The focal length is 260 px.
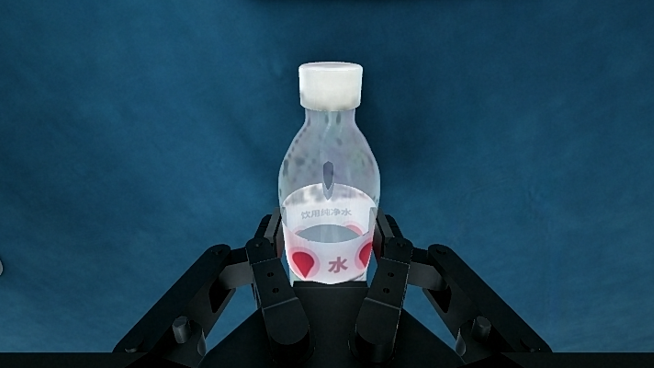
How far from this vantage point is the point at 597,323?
0.963 feet

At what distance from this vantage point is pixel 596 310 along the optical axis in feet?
0.922

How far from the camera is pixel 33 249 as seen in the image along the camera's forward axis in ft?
0.747

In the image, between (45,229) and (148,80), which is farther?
(45,229)

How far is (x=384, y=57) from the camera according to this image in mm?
150

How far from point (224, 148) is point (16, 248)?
224 mm

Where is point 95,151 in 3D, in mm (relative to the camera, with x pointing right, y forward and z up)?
(-162, 179, 23)

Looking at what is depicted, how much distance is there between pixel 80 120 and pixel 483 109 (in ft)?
0.860

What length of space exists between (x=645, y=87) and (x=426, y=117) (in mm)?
132

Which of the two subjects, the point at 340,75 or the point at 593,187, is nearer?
the point at 340,75

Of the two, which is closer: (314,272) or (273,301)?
(273,301)

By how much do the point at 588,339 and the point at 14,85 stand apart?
576mm

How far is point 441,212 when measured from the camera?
210 millimetres

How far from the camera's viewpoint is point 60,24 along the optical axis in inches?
5.47

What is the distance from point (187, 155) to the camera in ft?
0.594

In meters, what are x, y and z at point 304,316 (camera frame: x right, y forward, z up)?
(-0.007, 0.083, -0.042)

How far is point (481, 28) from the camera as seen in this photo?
0.143 metres
